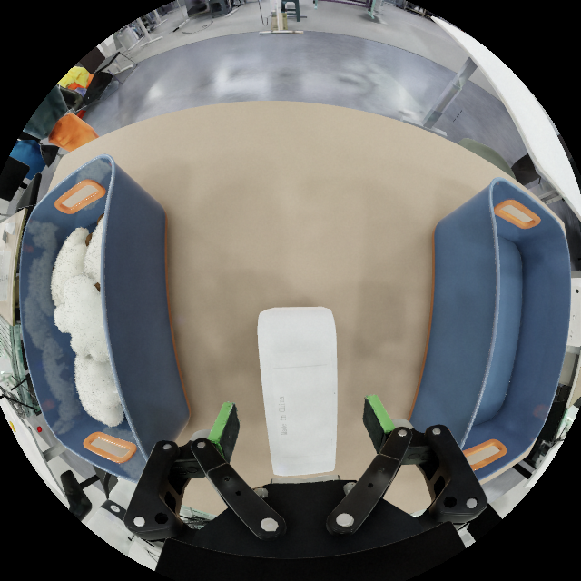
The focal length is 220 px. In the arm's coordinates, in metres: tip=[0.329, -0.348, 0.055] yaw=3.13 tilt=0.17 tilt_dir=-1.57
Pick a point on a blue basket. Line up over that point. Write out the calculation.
Blue basket: pixel (523, 308)
Going straight down, the gripper lands at: (298, 379)
Gap right in the image ≈ 0.323 m
Gap up in the image ≈ 0.039 m
Image right, in the arm's axes = (cos(yaw), sin(yaw)) = (cos(3.13), sin(3.13)) = (-1.000, 0.012)
Image up, in the arm's axes = (-sin(yaw), cos(yaw)) = (-0.012, -1.000)
Move = gap right × image right + gap up × image up = 0.323 × (-1.000, 0.012) + 0.039 × (-0.012, -1.000) = (-0.323, -0.035) m
New position = tip + move = (0.329, -0.348) + (-0.323, -0.035) = (0.006, -0.383) m
Distance to move = √((-0.323)² + (-0.035)²) = 0.325 m
Lined up before moving (within 0.02 m)? 0.325 ≥ 0.02, so no
